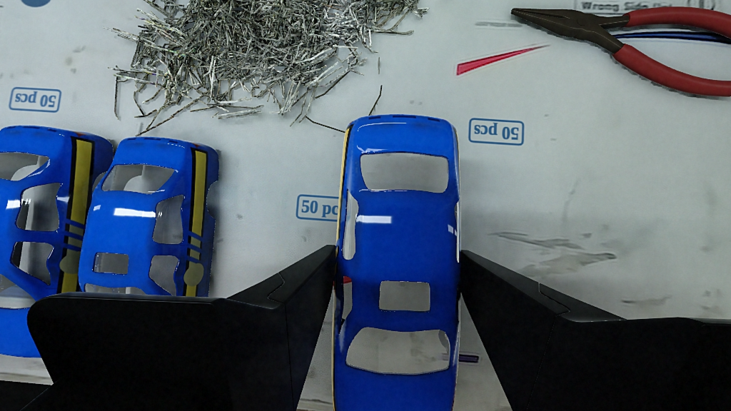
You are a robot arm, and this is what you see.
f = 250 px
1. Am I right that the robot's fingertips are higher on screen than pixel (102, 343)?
Yes.
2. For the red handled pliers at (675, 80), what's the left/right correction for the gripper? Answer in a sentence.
The left/right displacement of the red handled pliers at (675, 80) relative to the tool tip is 171 mm to the right.
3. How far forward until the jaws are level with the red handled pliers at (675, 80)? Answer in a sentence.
The remaining forward travel before the fingers are even with the red handled pliers at (675, 80) is 71 mm.
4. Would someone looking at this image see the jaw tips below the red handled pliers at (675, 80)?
Yes.
